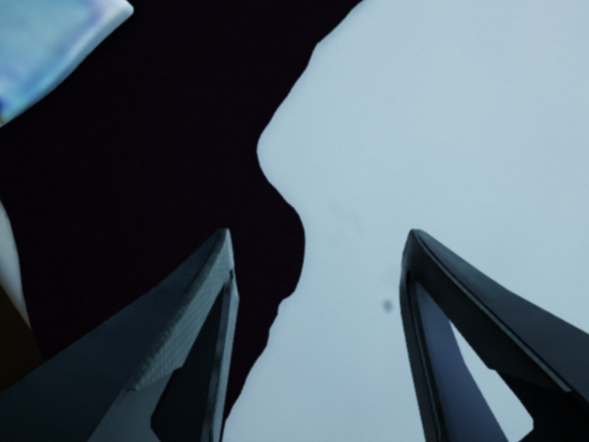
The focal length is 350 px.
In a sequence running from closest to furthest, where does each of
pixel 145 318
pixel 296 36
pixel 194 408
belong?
pixel 145 318, pixel 194 408, pixel 296 36

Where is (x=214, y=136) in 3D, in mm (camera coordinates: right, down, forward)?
(-53, -55, 231)

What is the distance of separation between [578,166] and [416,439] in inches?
8.35

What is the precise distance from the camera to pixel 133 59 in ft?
0.750

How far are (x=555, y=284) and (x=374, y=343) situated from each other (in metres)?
0.125

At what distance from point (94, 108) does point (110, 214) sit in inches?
2.81

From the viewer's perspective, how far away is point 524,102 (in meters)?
0.224

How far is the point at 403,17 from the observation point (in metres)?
0.222

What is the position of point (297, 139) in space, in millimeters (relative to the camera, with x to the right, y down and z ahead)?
(2, -53, 231)

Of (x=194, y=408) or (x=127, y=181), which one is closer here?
(x=194, y=408)

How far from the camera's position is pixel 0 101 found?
0.728ft

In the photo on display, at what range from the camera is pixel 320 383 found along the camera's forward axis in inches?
9.68

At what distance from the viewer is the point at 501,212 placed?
0.230 meters

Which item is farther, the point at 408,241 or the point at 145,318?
the point at 408,241

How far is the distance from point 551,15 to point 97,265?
1.099 feet

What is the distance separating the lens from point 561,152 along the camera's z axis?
0.740ft

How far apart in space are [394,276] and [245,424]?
150mm

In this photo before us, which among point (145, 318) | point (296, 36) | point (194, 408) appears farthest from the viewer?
point (296, 36)

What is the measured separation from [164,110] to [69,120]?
0.065 metres

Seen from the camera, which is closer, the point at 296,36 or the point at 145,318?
the point at 145,318

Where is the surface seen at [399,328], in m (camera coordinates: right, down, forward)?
(0.071, 0.073, 0.240)

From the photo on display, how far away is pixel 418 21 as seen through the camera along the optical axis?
22.2cm

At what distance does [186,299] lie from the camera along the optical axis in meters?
0.065
